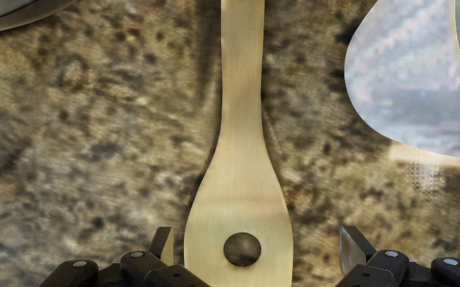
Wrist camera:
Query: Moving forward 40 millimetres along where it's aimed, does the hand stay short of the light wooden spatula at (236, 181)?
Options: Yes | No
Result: No
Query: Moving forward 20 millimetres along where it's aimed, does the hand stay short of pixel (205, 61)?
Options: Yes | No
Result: Yes
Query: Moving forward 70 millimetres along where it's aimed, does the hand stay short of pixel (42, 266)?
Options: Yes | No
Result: No
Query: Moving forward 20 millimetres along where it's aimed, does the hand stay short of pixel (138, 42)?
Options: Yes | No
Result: Yes
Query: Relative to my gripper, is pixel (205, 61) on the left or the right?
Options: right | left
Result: left
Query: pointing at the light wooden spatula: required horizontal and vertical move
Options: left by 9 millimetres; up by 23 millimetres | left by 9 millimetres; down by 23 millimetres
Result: left by 9 millimetres; up by 23 millimetres
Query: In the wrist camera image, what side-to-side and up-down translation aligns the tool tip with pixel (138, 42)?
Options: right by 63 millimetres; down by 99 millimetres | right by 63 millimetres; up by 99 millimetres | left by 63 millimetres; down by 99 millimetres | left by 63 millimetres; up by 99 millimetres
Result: left by 63 millimetres; up by 99 millimetres
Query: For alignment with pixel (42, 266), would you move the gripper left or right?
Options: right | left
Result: left
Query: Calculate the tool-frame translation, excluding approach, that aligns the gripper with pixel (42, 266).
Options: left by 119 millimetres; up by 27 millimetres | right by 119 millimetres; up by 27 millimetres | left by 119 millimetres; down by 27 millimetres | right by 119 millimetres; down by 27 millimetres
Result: left by 119 millimetres; down by 27 millimetres
